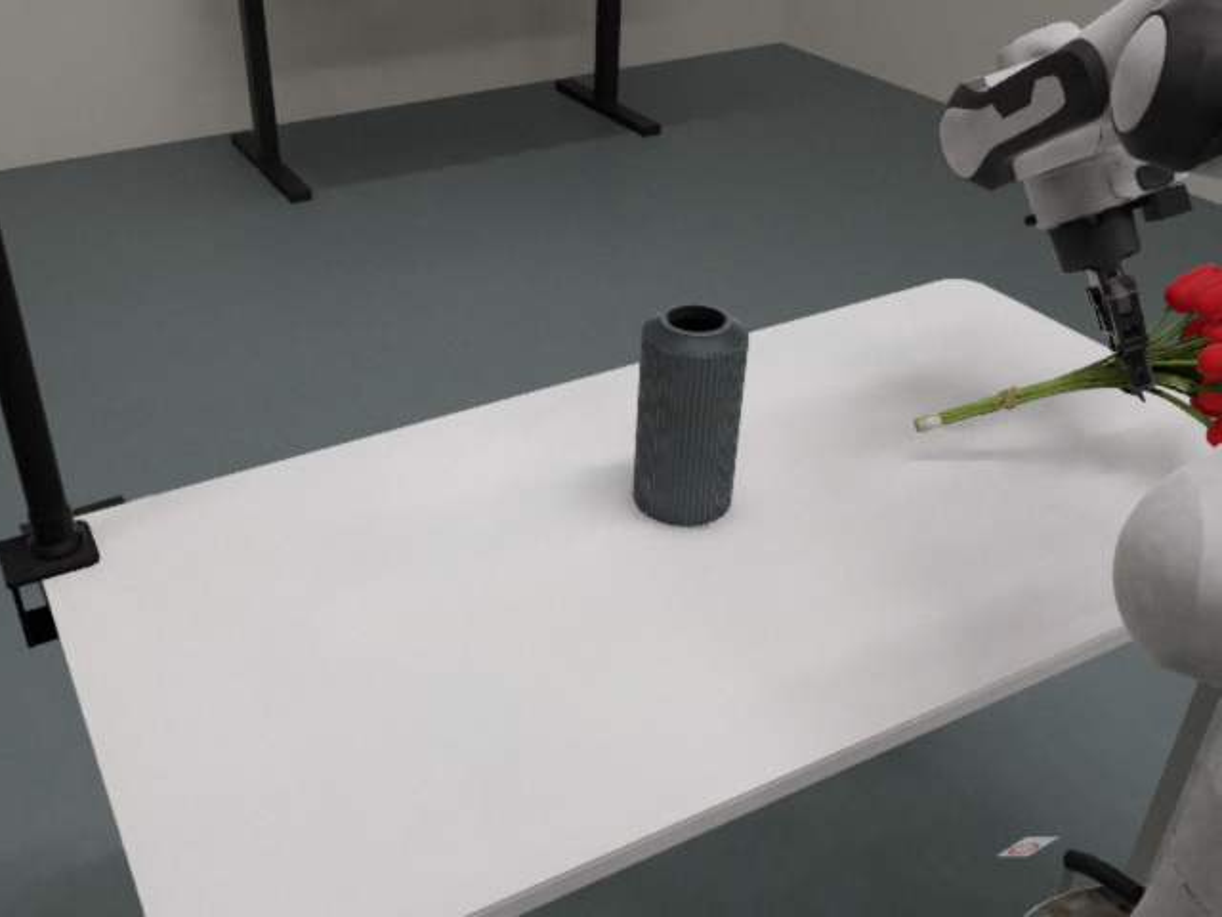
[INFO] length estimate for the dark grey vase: 8.2 inches
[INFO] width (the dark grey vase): 3.7 inches
